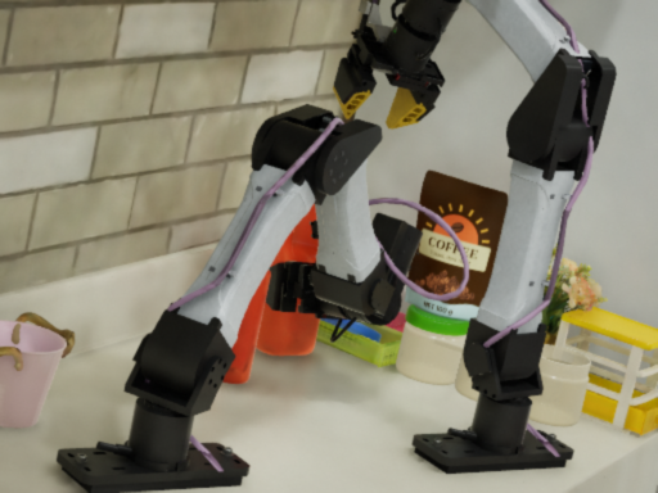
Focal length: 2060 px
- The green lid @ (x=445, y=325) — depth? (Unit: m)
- around 2.61 m
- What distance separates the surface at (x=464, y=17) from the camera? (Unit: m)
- around 2.82 m
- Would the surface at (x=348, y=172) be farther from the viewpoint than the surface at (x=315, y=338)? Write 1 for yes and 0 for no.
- 0
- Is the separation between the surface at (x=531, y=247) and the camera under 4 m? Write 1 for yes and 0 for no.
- 1
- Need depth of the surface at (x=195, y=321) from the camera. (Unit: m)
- around 2.10 m
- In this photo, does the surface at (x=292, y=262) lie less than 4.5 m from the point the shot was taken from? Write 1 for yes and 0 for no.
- 1
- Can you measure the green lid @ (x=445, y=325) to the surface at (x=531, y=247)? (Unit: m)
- around 0.32 m
